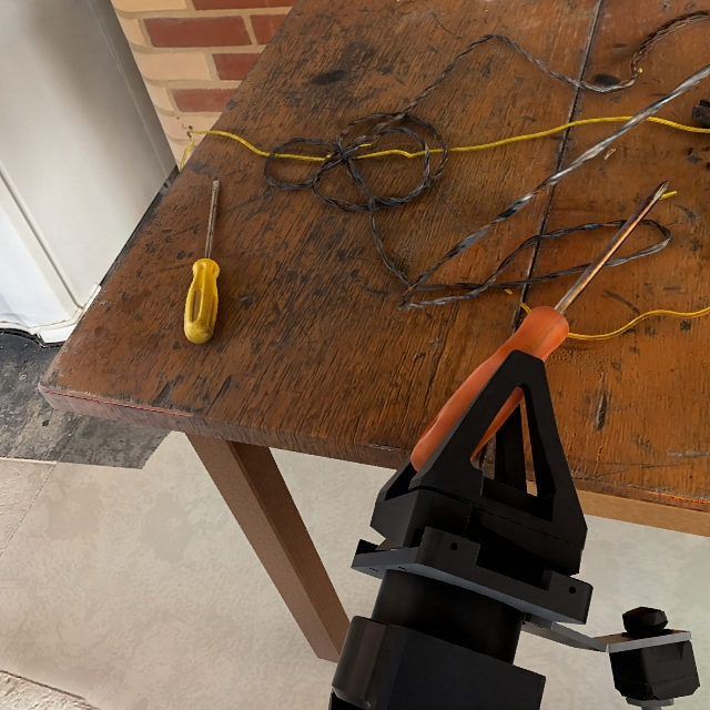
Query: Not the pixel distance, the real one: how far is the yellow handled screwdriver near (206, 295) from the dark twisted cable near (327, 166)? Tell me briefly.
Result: 17.3 centimeters
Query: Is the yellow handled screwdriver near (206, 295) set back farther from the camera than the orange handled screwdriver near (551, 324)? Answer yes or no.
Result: Yes.
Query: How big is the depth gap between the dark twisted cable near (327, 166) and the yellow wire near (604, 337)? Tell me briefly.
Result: Approximately 15.8 centimeters.
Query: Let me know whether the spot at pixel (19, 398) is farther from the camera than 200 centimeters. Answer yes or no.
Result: No.
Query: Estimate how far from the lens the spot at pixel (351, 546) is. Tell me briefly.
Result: 126.0 centimeters from the camera.
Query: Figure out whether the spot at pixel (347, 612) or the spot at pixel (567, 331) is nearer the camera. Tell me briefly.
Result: The spot at pixel (567, 331) is closer.
